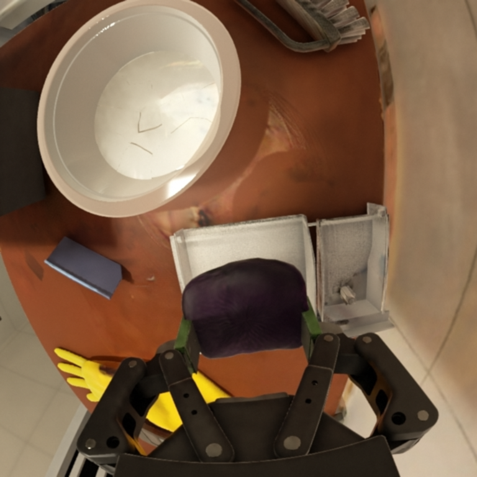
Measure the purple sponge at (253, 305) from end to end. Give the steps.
Physical size ~ 7.2 cm
Opposite edges: (183, 314), (307, 299)
Size in the image = sqrt((307 - 183)**2 + (314 - 299)**2) = 125 px
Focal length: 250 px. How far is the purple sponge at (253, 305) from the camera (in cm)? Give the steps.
Distance from the camera = focal length * physical size / size in the image = 250 * 7.2 / 125 = 14.4 cm
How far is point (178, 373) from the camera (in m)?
0.10
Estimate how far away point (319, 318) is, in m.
0.22
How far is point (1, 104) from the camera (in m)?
0.12
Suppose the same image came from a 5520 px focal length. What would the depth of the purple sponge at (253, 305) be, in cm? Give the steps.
Distance from the camera = focal length * physical size / size in the image = 5520 * 7.2 / 125 = 318.0 cm
